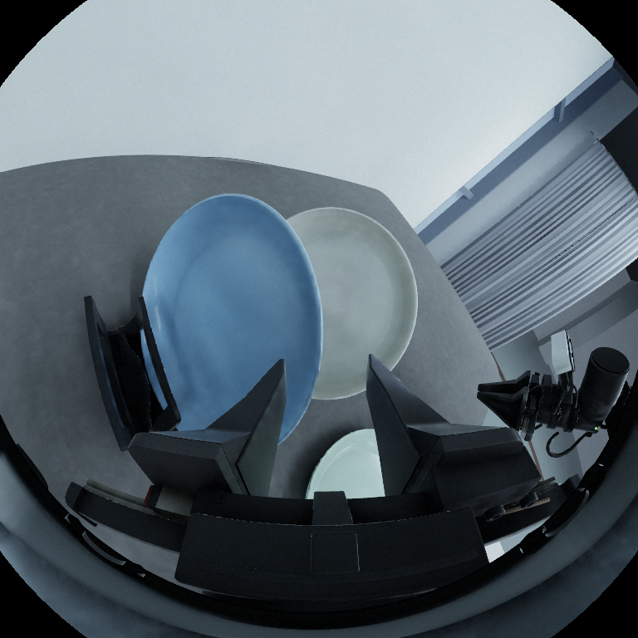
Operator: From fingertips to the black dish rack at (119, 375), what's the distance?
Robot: The gap between the jaw tips and the black dish rack at (119, 375) is about 20.8 centimetres.
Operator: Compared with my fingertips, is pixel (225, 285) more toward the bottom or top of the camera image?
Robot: Pixel (225, 285) is nearer the top of the camera image than the fingertips.
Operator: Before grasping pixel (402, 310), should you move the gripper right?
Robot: Yes.
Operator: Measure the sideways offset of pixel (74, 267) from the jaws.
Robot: Laterally, pixel (74, 267) lies away from the gripper tips by 28.6 centimetres to the left.
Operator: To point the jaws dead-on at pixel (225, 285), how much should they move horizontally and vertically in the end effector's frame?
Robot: You point straight at pixel (225, 285) after moving 7.7 centimetres to the left and 1.1 centimetres up.
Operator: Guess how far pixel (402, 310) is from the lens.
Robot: Pixel (402, 310) appears at a camera distance of 25.3 centimetres.
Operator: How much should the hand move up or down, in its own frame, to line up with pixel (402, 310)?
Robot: The up/down move of the end effector in its own frame that lines it up with pixel (402, 310) is 2.8 centimetres down.
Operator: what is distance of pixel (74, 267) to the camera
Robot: From the lens, pixel (74, 267) is about 21.9 centimetres away.
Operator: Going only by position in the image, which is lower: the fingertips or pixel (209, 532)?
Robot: Pixel (209, 532) is lower in the image.
